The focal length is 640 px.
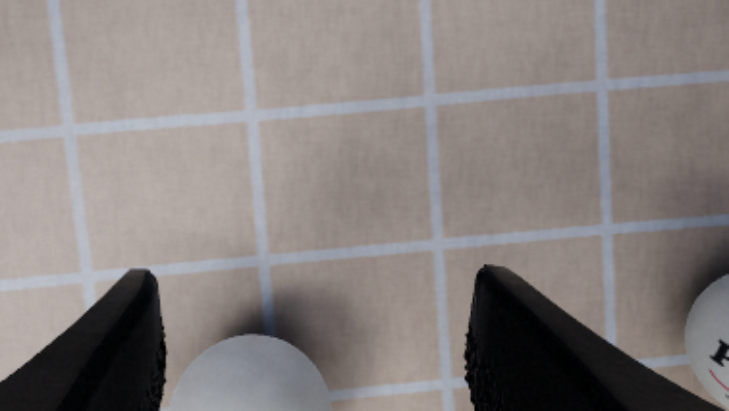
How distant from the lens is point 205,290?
6.82 inches

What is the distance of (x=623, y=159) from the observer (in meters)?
0.182

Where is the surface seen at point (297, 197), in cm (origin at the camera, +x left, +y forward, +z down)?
(1.8, 17.3, -0.2)

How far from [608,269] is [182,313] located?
120mm

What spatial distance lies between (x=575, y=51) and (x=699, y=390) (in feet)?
0.345

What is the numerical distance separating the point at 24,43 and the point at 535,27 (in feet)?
0.442

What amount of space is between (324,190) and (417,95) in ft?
0.117

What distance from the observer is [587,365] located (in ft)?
0.273

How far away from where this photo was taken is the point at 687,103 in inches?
7.17

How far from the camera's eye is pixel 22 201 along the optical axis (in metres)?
0.164

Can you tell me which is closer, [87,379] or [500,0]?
[87,379]

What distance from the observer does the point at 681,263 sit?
18.8cm

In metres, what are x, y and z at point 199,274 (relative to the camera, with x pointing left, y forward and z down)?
(0.045, 0.173, 0.019)

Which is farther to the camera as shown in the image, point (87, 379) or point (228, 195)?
point (228, 195)

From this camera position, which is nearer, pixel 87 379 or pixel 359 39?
pixel 87 379

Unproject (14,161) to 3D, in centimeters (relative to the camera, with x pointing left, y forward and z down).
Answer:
(9.2, 16.3, -1.2)

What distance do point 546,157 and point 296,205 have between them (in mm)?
70

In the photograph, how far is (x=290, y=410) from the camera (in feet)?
0.471

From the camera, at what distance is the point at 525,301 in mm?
100

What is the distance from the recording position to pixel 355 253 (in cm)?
17.7
